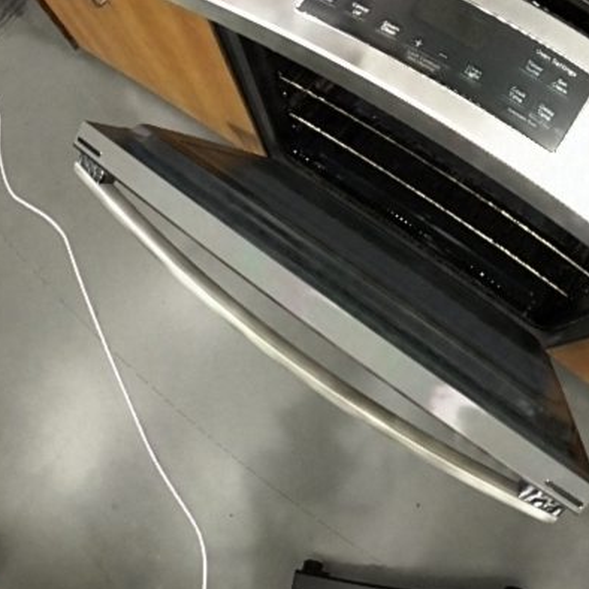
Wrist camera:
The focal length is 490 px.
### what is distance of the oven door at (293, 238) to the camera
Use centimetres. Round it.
53

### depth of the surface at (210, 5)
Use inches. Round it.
16

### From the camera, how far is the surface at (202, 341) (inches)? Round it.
50

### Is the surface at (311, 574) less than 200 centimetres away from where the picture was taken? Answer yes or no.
yes

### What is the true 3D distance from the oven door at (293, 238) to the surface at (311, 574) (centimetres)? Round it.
89

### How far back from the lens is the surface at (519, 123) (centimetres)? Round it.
33

